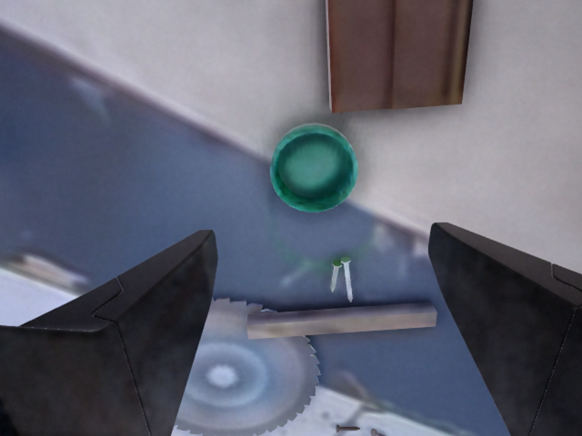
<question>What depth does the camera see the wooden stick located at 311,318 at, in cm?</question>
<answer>Approximately 20.5 cm.</answer>
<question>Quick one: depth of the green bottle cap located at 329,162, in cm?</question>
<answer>Approximately 17.4 cm.</answer>
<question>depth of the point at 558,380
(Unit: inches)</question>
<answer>Approximately 2.5 in.</answer>
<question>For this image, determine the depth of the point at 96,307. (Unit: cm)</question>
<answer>Approximately 6.5 cm.</answer>
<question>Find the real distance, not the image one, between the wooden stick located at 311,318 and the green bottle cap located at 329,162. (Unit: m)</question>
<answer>Approximately 0.086 m.</answer>
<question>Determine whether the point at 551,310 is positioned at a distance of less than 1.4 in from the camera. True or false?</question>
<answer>False.</answer>
